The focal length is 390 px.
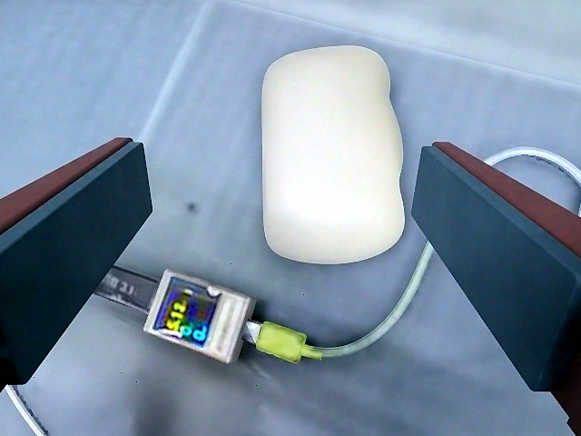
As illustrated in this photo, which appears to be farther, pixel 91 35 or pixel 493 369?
pixel 91 35

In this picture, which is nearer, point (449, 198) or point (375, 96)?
point (449, 198)

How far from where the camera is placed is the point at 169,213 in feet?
0.589

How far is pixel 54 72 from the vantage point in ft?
0.676

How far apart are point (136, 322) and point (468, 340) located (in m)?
0.136

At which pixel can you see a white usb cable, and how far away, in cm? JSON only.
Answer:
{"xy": [271, 343], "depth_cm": 15.2}

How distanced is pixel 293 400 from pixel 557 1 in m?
0.201

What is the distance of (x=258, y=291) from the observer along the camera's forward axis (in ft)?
0.545

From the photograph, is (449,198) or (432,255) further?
(432,255)

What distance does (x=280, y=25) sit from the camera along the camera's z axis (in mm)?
192

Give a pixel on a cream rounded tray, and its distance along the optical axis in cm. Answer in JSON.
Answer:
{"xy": [314, 215], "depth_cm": 15.1}

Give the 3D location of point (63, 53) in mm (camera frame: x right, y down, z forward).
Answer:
(-121, -88, 208)

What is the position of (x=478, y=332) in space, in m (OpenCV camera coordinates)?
(0.071, 0.044, 0.151)

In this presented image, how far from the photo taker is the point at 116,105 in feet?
0.643

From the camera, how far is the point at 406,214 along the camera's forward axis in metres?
0.164

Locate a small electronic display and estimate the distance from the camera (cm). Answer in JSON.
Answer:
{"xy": [213, 320], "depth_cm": 15.4}

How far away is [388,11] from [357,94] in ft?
0.181

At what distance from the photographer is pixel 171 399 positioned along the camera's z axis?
16.2cm

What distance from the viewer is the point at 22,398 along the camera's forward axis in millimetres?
171

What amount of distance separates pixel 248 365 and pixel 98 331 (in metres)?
0.069
